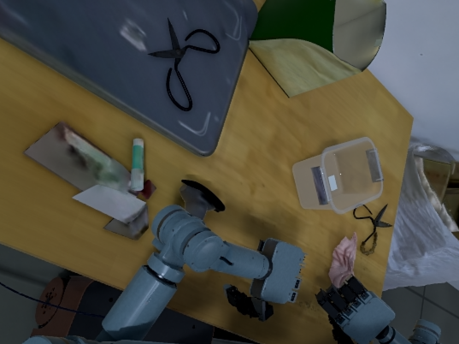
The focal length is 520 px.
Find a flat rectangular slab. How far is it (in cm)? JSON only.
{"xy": [64, 161], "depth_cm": 91.0}
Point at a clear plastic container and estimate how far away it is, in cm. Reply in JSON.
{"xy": [337, 186], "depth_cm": 147.3}
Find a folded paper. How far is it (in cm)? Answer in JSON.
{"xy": [97, 198], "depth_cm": 94.6}
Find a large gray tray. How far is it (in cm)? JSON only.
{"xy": [73, 45], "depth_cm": 93.1}
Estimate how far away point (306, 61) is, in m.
1.23
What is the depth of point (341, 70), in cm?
119.6
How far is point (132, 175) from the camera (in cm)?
98.9
